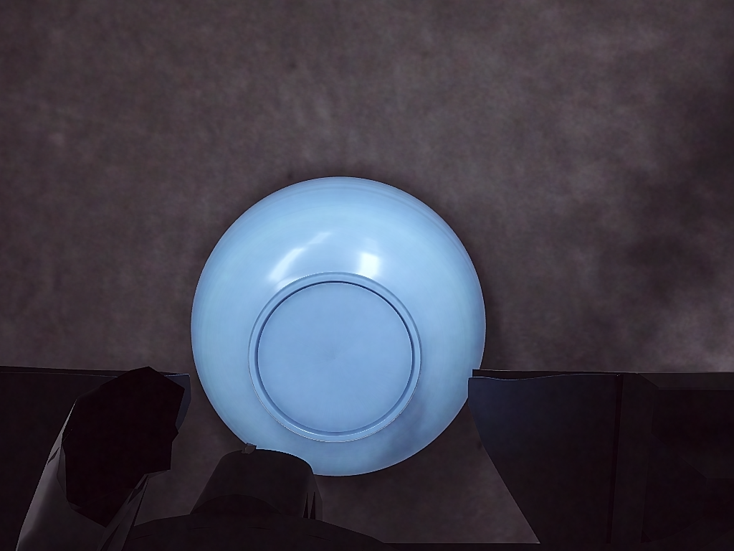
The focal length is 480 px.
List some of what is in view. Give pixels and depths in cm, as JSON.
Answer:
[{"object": "blue bowl", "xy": [371, 289], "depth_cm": 16.8}]

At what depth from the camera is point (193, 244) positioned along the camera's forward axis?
0.734 feet

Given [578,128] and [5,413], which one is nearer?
[5,413]

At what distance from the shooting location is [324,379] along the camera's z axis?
0.173 m

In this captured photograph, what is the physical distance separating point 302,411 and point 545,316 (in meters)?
0.126

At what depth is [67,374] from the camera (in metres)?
0.092

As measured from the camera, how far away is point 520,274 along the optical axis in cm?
22.8

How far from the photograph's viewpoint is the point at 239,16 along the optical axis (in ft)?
0.691

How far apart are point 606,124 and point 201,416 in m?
0.234

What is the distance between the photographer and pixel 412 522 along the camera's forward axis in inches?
9.63

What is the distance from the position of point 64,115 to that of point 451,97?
17.3 cm

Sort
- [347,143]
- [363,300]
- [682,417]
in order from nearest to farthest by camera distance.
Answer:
[682,417] → [363,300] → [347,143]

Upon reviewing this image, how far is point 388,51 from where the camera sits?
0.213 meters

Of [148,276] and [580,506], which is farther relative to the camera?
[148,276]

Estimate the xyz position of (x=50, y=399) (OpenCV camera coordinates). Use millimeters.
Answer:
(-58, 23, 88)

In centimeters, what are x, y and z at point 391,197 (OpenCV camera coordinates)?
(1.0, -3.2, 19.6)

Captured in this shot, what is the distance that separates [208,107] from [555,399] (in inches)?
7.54

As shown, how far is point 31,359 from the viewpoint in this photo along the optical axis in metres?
0.230
